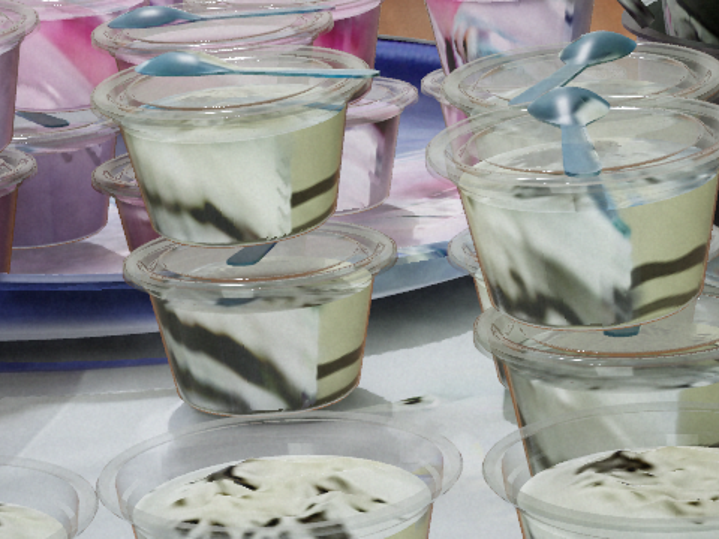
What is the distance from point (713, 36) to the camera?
0.767 m

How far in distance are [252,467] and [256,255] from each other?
0.163 metres

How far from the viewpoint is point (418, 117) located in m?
1.085

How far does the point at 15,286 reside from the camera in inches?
28.58

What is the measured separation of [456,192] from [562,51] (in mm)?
258

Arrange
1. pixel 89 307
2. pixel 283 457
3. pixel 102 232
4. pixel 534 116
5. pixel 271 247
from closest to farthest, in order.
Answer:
pixel 283 457, pixel 534 116, pixel 271 247, pixel 89 307, pixel 102 232

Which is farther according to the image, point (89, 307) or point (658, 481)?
point (89, 307)

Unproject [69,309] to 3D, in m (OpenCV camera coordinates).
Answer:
(-0.091, 0.012, 0.737)

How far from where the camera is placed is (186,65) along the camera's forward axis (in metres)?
0.676

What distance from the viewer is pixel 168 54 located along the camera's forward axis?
2.240 ft

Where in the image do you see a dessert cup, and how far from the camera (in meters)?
(614, 235), 0.562 meters

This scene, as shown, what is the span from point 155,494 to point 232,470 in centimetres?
1.8

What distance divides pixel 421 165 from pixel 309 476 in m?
0.487

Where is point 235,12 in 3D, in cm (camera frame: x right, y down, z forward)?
(-4.1, -8.6, 78.6)

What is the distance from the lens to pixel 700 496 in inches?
19.54

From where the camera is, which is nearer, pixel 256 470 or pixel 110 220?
pixel 256 470

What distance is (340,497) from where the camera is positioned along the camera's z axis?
0.500m

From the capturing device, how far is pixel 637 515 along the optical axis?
0.484m
